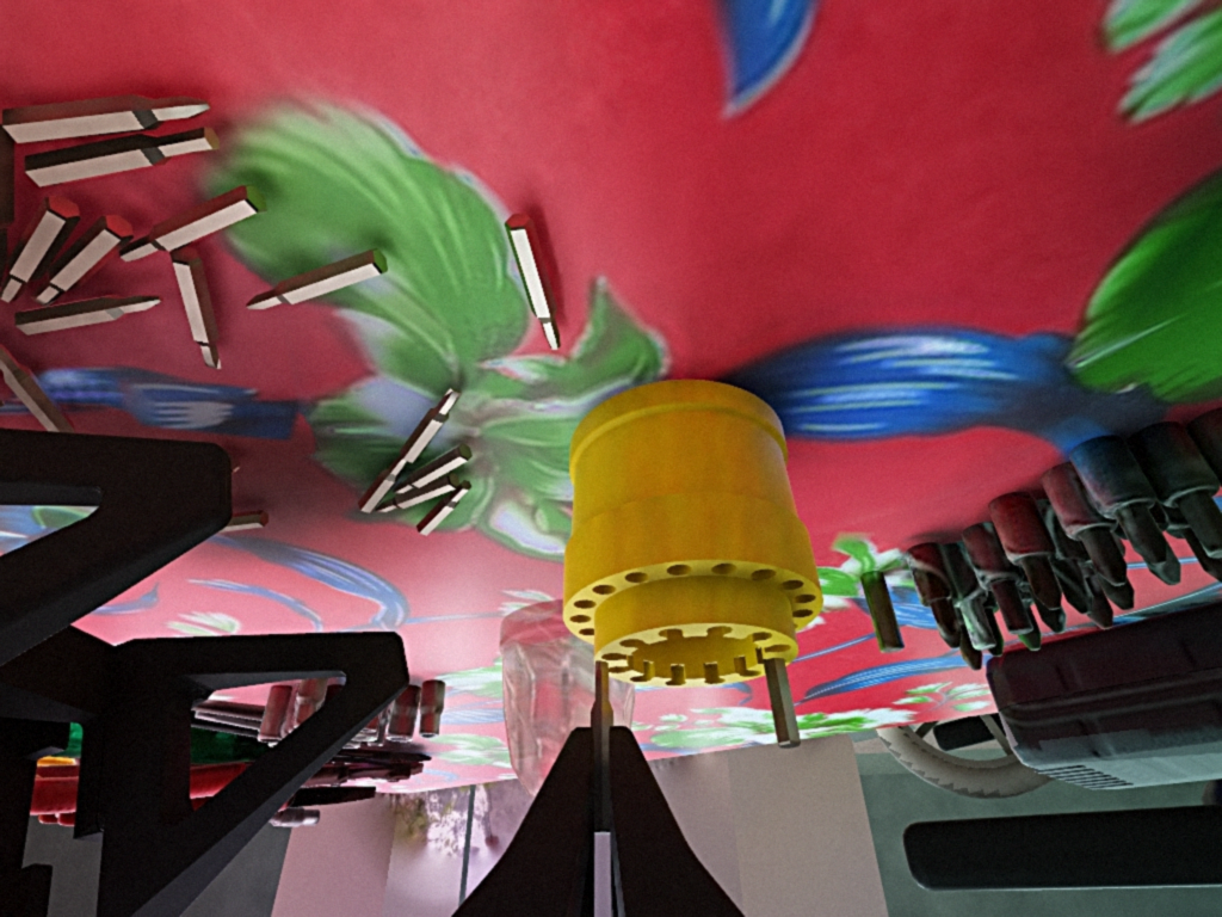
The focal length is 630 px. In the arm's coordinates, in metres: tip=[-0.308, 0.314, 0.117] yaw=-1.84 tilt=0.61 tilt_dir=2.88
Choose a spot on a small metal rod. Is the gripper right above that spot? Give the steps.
Small metal rod: at (48, 167)
Spot straight below the gripper: (601, 600)
Gap right in the image ≈ -0.075 m
Gap up in the image ≈ 0.063 m
Image right, in the arm's axes = (cos(yaw), sin(yaw)) = (cos(-1.84), sin(-1.84)) = (-0.266, -0.964)
Image up, in the arm's axes = (-sin(yaw), cos(yaw)) = (0.964, -0.266)
Move = gap right · image right + gap up · image up = -0.075 · (-0.266, -0.964) + 0.063 · (0.964, -0.266) = (0.081, 0.056) m
Goal = tip + move = (-0.308, 0.314) + (0.081, 0.056) = (-0.227, 0.370) m
Length of the move = √(0.081² + 0.056²) = 0.098 m
Lined up (within 0.02 m)? 0.098 ≥ 0.02, so no
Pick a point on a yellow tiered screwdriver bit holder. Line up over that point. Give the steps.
Yellow tiered screwdriver bit holder: at (734, 576)
Spot straight below the gripper: (601, 600)
Gap right in the image ≈ 0.022 m
Gap up in the image ≈ 0.009 m
Image right, in the arm's axes = (cos(yaw), sin(yaw)) = (cos(-1.84), sin(-1.84)) = (-0.266, -0.964)
Image up, in the arm's axes = (-sin(yaw), cos(yaw)) = (0.964, -0.266)
Move = gap right · image right + gap up · image up = 0.022 · (-0.266, -0.964) + 0.009 · (0.964, -0.266) = (0.003, -0.024) m
Goal = tip + move = (-0.308, 0.314) + (0.003, -0.024) = (-0.305, 0.290) m
Length of the move = √(0.003² + (-0.024)²) = 0.024 m
Lined up already (within 0.02 m)? 0.024 ≥ 0.02, so no
